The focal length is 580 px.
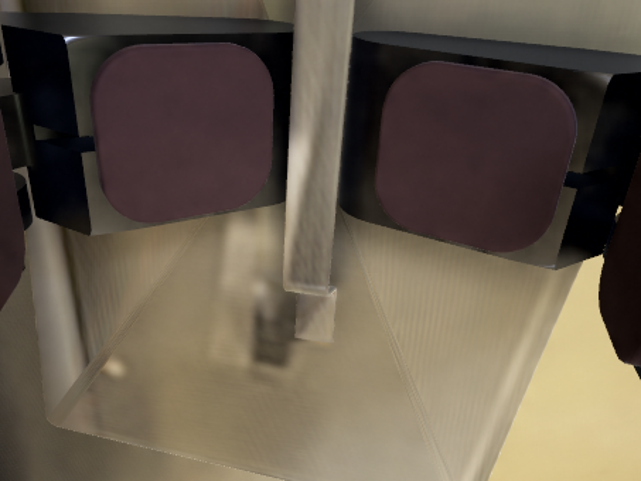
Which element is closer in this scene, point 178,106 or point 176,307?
point 178,106

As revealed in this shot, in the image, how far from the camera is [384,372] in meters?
0.153

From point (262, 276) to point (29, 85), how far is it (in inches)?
2.79

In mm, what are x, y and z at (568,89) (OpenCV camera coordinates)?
(37, -23, 88)

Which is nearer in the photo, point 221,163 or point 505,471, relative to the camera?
point 221,163

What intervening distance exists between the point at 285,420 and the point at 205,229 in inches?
2.46

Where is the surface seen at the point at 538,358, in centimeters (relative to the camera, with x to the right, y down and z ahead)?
(5.4, 2.9, 14.3)

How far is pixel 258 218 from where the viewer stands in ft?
0.456

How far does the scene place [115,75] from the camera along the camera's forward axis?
88mm

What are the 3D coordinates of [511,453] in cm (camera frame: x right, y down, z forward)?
(8.2, 9.2, 24.8)

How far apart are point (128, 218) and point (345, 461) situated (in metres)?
0.106

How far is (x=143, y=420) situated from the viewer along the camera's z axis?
0.575ft

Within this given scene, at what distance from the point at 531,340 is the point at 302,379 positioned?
0.061 m

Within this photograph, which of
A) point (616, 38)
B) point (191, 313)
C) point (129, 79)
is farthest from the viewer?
point (191, 313)

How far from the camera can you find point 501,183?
0.313 ft

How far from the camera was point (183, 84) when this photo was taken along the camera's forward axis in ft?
0.310

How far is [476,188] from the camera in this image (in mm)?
98

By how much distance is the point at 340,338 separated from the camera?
15.0cm

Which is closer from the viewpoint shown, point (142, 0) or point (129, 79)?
point (129, 79)

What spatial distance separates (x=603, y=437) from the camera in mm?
236

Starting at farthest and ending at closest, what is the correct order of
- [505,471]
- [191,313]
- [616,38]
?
[505,471]
[191,313]
[616,38]

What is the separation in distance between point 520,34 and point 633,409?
178 mm

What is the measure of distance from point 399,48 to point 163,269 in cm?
8.5
